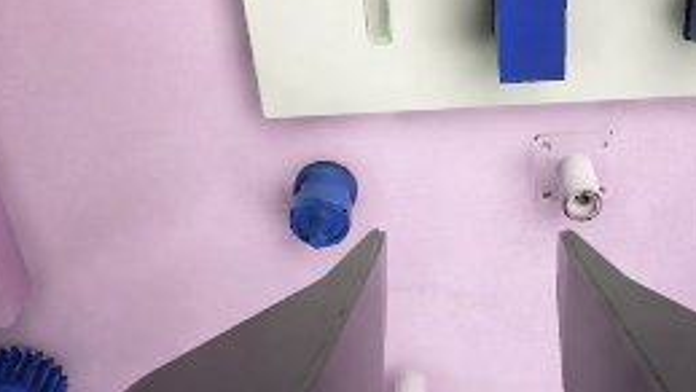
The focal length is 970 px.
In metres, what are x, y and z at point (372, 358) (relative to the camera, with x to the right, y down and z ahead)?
(0.004, 0.024, 0.145)

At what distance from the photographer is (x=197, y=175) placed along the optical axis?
0.737 feet

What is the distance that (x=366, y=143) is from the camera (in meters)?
0.217

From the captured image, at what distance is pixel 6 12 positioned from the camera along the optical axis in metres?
0.206

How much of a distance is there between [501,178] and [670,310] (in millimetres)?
100

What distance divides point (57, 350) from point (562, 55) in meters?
0.154

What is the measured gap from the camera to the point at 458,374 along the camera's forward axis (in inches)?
9.94

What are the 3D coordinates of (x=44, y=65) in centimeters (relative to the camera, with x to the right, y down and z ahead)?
(-6.3, -2.7, 21.2)

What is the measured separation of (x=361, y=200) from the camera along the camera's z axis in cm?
22.5

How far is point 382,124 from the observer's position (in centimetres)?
21.4

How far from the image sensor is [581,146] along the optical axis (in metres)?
0.211

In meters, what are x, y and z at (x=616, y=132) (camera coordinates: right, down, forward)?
(0.059, -0.014, 0.210)

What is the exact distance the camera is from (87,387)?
26.3cm

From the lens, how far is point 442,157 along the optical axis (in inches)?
8.55

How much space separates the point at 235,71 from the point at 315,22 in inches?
1.00
